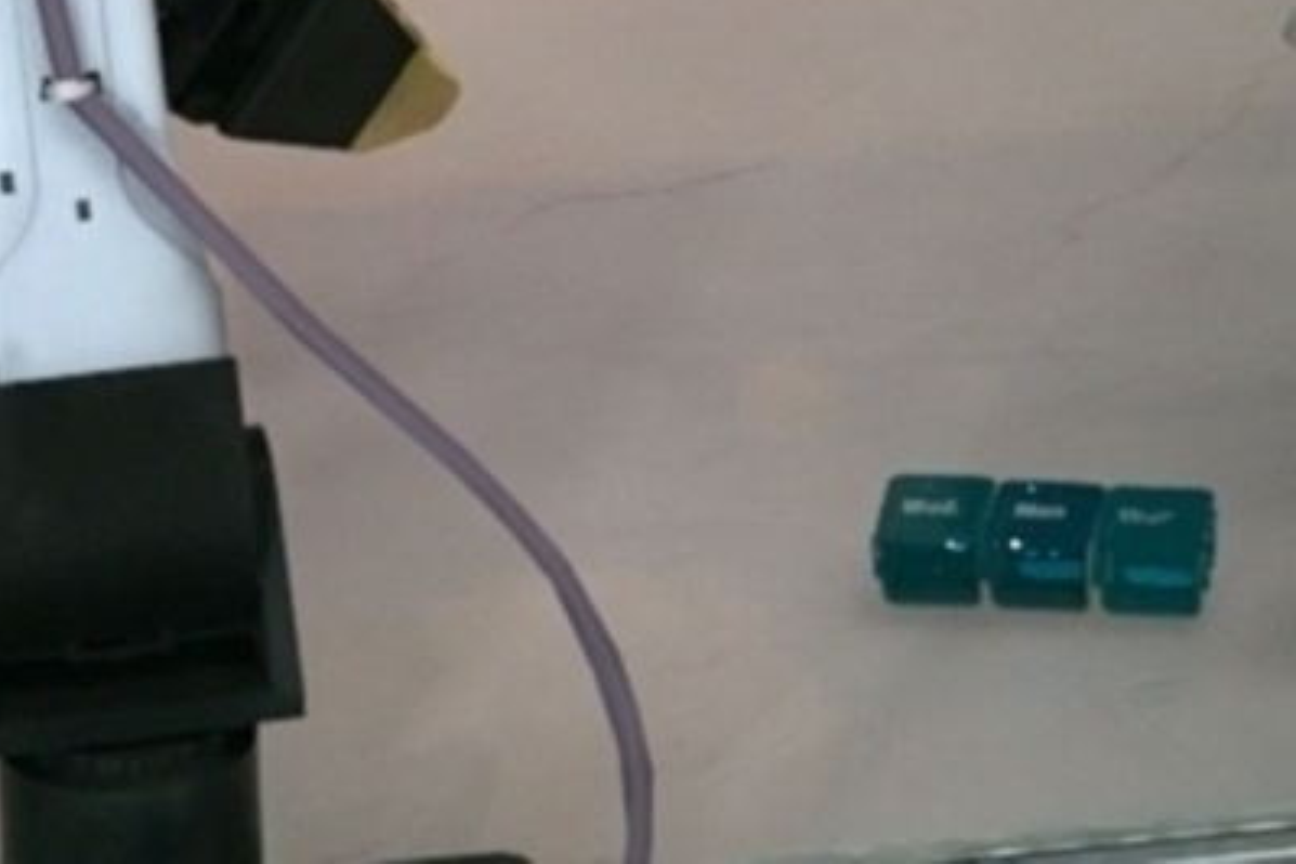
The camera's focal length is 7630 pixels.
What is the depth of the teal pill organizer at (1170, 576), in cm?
197.9
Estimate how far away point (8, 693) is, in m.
1.790
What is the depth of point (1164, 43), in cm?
237.1
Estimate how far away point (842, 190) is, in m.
2.283
